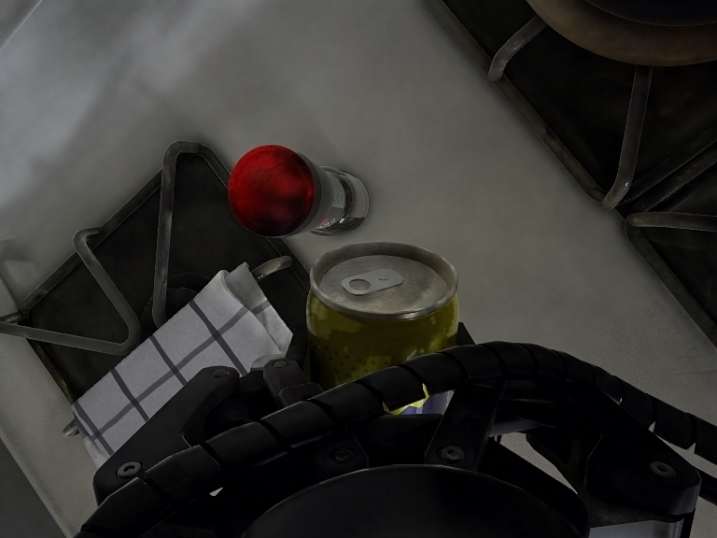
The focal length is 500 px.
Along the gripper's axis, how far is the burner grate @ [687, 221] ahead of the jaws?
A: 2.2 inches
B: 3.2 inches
A
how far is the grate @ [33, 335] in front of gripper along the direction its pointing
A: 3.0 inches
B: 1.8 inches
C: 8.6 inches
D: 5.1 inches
D
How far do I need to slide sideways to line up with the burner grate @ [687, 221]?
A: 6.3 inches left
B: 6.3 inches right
B
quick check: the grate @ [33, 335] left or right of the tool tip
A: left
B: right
A
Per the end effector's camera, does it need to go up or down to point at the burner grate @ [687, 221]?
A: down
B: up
B
